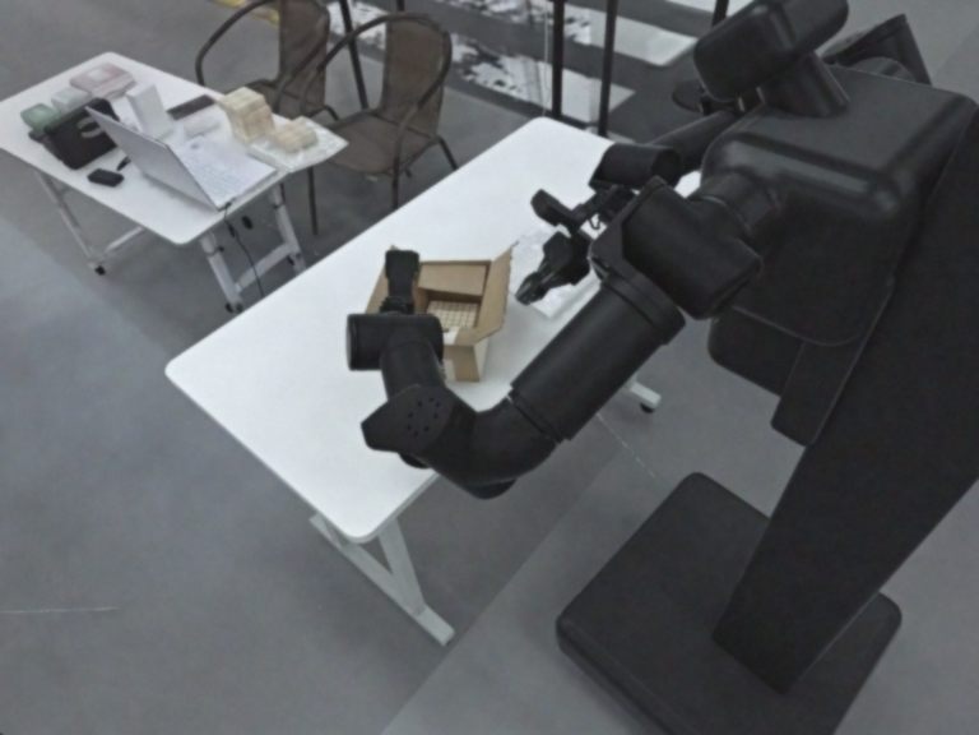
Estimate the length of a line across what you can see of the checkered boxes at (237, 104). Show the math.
Physical span ≈ 11.4 cm
Endpoints: (224, 110), (259, 94)
Apparent span = √((259 − 224)² + (110 − 94)²) = 38 px
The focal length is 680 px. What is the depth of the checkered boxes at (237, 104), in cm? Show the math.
Distance = focal length × physical span ÷ apparent span = 680 × 11.4 ÷ 38 = 204.0 cm
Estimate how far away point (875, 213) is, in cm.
63.2
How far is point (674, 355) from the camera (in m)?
2.326
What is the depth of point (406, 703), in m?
1.647
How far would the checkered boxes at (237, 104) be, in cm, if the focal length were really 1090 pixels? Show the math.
Distance = focal length × physical span ÷ apparent span = 1090 × 11.4 ÷ 38 = 327.0 cm
